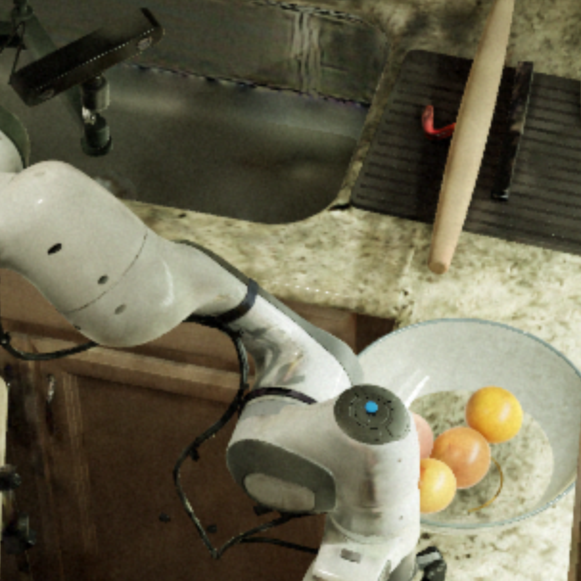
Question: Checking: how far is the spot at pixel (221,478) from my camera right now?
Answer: approximately 3.52 metres

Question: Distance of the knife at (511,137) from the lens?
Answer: approximately 3.28 metres

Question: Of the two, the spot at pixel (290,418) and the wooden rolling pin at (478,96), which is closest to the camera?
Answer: the spot at pixel (290,418)

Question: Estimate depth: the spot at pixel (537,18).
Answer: approximately 3.47 metres

